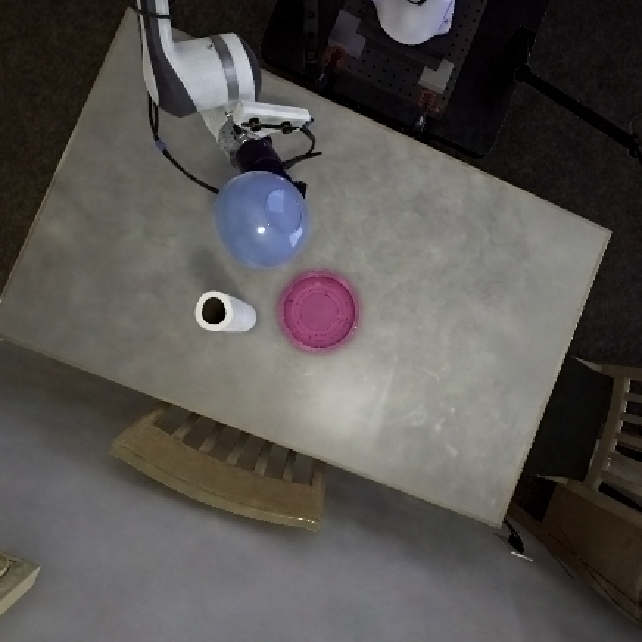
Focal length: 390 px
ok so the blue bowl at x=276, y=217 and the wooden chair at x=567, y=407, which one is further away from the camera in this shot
wooden chair

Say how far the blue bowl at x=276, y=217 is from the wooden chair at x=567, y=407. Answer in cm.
114

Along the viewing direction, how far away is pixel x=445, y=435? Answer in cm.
88

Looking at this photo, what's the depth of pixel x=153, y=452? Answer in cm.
74

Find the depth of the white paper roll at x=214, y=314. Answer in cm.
67

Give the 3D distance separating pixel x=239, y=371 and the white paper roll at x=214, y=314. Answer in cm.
23

